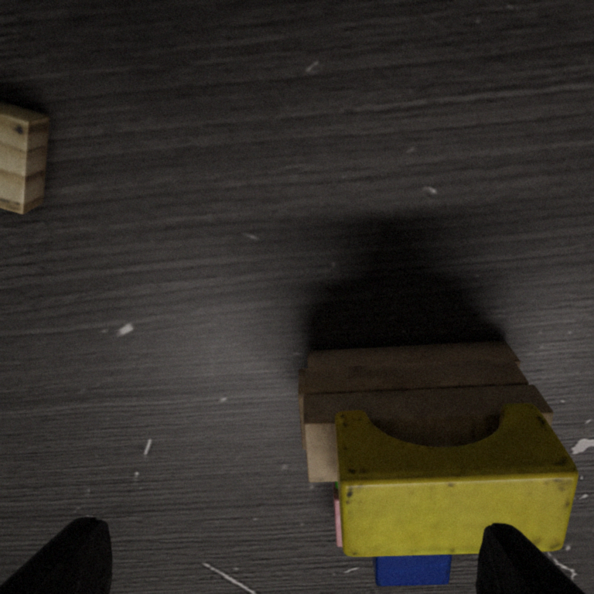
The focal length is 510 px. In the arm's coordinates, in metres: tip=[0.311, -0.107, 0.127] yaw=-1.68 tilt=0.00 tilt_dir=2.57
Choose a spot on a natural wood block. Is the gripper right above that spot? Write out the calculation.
Natural wood block: pixel (495, 368)
Spot straight below the gripper: (297, 300)
Gap right in the image ≈ 0.067 m
Gap up in the image ≈ -0.014 m
Image right, in the arm's axes = (cos(yaw), sin(yaw)) = (cos(-1.68), sin(-1.68)) = (-0.109, -0.994)
Image up, in the arm's axes = (-sin(yaw), cos(yaw)) = (0.994, -0.109)
Move = gap right · image right + gap up · image up = 0.067 · (-0.109, -0.994) + (-0.014) · (0.994, -0.109) = (-0.021, -0.065) m
New position = tip + move = (0.311, -0.107) + (-0.021, -0.065) = (0.290, -0.172) m
Distance to move = √((-0.021)² + (-0.065)²) = 0.068 m
Lined up (within 0.02 m)? 0.068 ≥ 0.02, so no
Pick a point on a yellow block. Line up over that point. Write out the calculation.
Yellow block: pixel (539, 481)
Spot straight below the gripper: (297, 300)
Gap right in the image ≈ 0.060 m
Gap up in the image ≈ -0.013 m
Image right, in the arm's axes = (cos(yaw), sin(yaw)) = (cos(-1.68), sin(-1.68)) = (-0.109, -0.994)
Image up, in the arm's axes = (-sin(yaw), cos(yaw)) = (0.994, -0.109)
Move = gap right · image right + gap up · image up = 0.060 · (-0.109, -0.994) + (-0.013) · (0.994, -0.109) = (-0.019, -0.058) m
New position = tip + move = (0.311, -0.107) + (-0.019, -0.058) = (0.292, -0.165) m
Distance to move = √((-0.019)² + (-0.058)²) = 0.061 m
Already lined up (within 0.02 m)? 0.061 ≥ 0.02, so no
